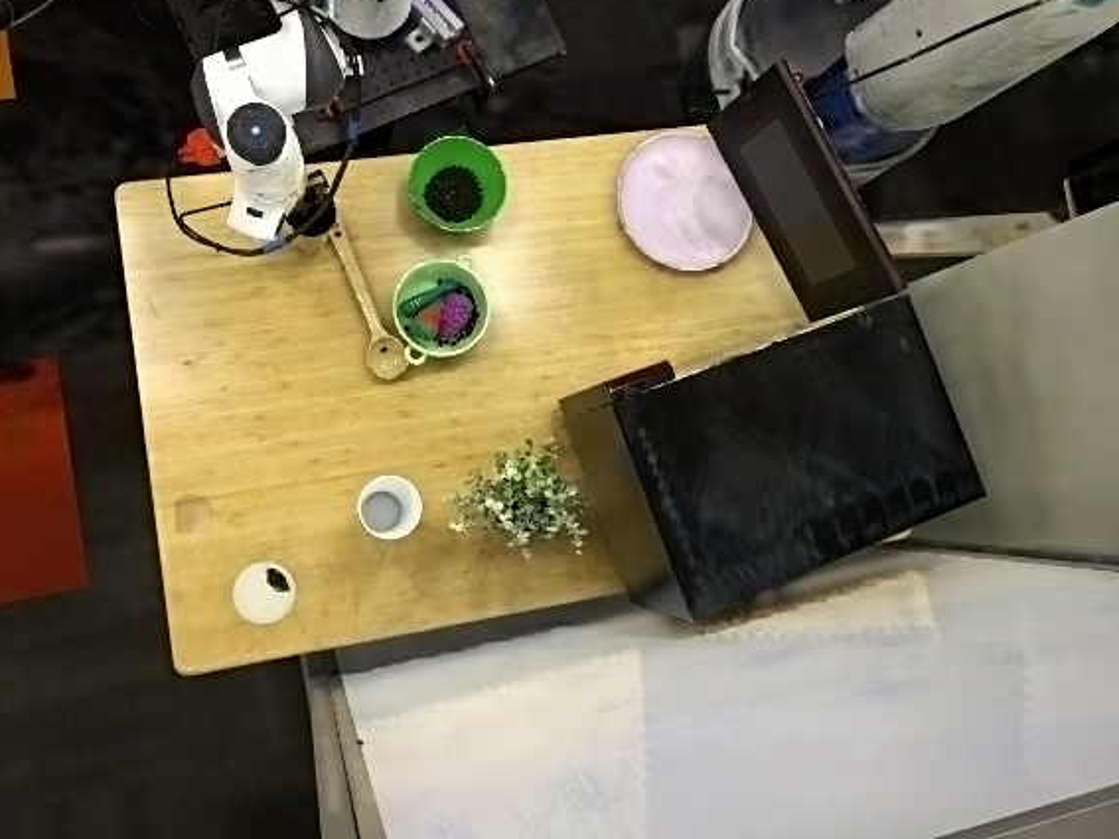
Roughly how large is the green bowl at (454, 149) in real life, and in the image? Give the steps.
Actual span ≈ 15.8 cm
Edge pixels: (408, 183), (506, 183)
Span in the image = 506 − 408 = 98 px
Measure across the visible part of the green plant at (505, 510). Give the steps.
Actual span ≈ 18.8 cm
Edge pixels: (450, 526), (575, 492)
Span in the image = √((575 − 450)² + (526 − 492)²) = 130 px
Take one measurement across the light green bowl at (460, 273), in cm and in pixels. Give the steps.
Actual span ≈ 15.7 cm
Edge pixels: (427, 261), (455, 355)
Span in the image = √((455 − 427)² + (355 − 261)²) = 98 px
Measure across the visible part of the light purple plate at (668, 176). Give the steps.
Actual span ≈ 24.8 cm
Edge pixels: (647, 139), (711, 268)
Span in the image = √((711 − 647)² + (268 − 139)²) = 144 px
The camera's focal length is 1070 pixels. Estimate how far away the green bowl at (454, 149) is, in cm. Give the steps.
Distance = focal length × actual span ÷ span in the image = 1070 × 15.8 ÷ 98 = 172.5 cm
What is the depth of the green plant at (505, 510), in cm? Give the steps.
Distance = focal length × actual span ÷ span in the image = 1070 × 18.8 ÷ 130 = 154.7 cm
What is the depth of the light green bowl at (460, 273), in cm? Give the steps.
Distance = focal length × actual span ÷ span in the image = 1070 × 15.7 ÷ 98 = 171.4 cm
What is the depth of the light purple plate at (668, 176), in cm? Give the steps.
Distance = focal length × actual span ÷ span in the image = 1070 × 24.8 ÷ 144 = 184.3 cm
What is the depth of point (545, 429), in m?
1.734
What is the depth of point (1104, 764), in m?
0.772
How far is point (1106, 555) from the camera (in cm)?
142.2
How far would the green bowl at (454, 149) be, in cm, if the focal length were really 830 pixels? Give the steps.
Distance = focal length × actual span ÷ span in the image = 830 × 15.8 ÷ 98 = 133.8 cm
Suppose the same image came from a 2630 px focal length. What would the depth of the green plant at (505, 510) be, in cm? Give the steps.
Distance = focal length × actual span ÷ span in the image = 2630 × 18.8 ÷ 130 = 380.3 cm
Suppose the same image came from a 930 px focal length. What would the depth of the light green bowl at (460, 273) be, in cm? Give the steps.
Distance = focal length × actual span ÷ span in the image = 930 × 15.7 ÷ 98 = 149.0 cm
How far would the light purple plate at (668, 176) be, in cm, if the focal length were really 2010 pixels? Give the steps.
Distance = focal length × actual span ÷ span in the image = 2010 × 24.8 ÷ 144 = 346.2 cm
